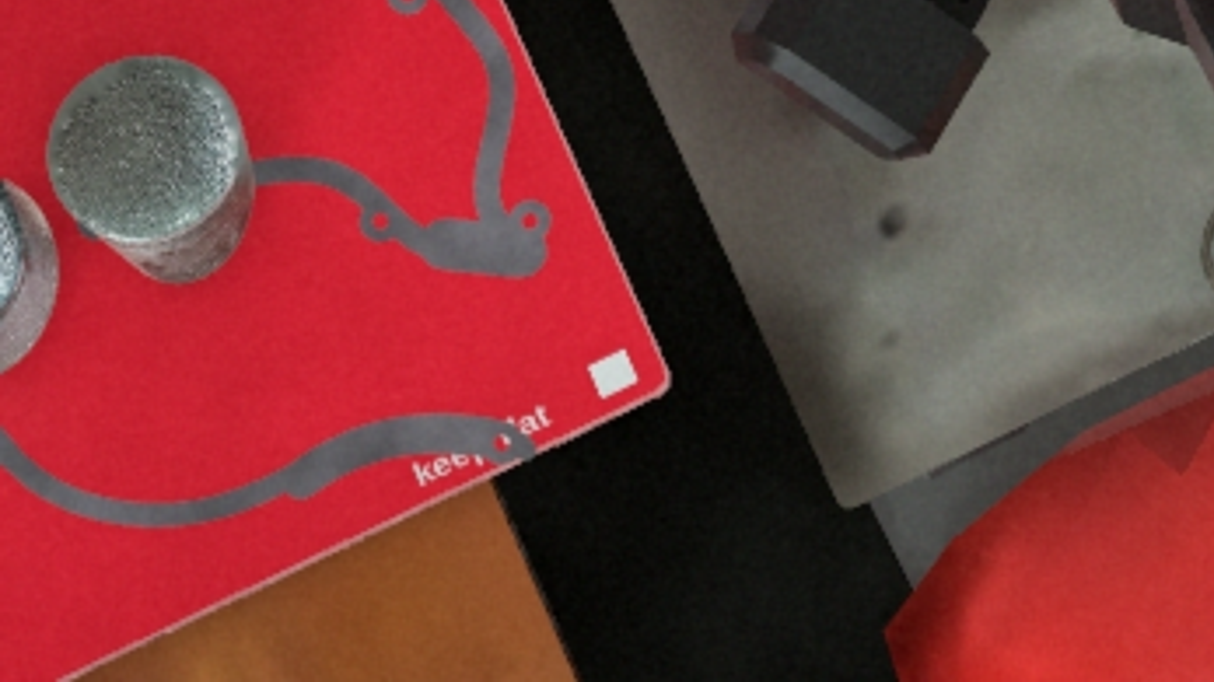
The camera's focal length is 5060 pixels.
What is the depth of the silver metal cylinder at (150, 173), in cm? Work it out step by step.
Physical size ≈ 5.6 cm
Edges: (99, 237), (220, 87)
Size in pixels = sqrt((220 - 99)^2 + (237 - 87)^2) = 193 px
Distance = focal length * physical size / size in pixels = 5060 * 5.6 / 193 = 146.8 cm
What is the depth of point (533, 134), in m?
1.53
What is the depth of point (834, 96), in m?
1.38
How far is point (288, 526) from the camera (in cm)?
151.0
